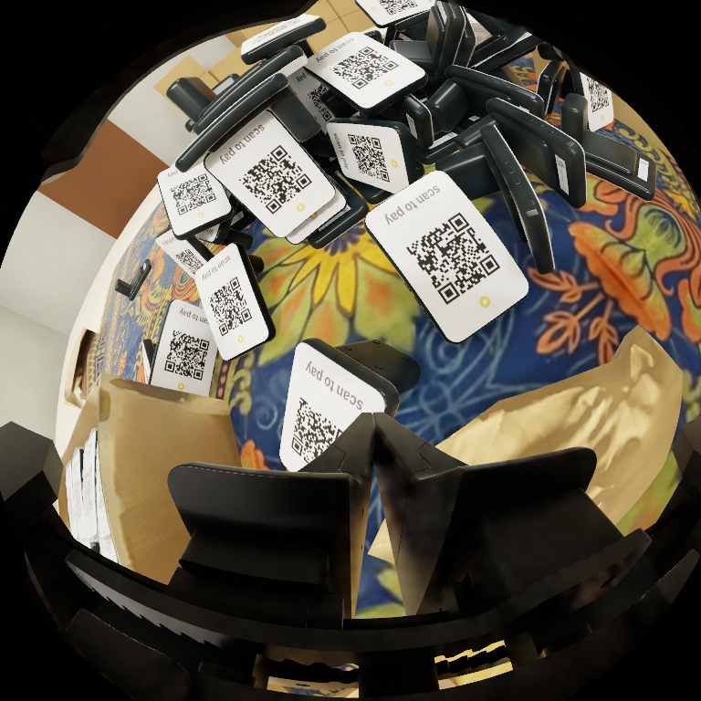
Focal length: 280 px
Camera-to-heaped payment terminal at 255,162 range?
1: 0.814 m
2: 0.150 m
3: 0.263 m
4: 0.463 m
3: 0.263 m
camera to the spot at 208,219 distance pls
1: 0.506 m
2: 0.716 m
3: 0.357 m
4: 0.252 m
3: 0.357 m
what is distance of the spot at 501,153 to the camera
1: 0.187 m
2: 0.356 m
1: 0.187 m
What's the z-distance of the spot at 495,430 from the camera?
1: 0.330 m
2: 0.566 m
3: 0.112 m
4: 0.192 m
4: 0.192 m
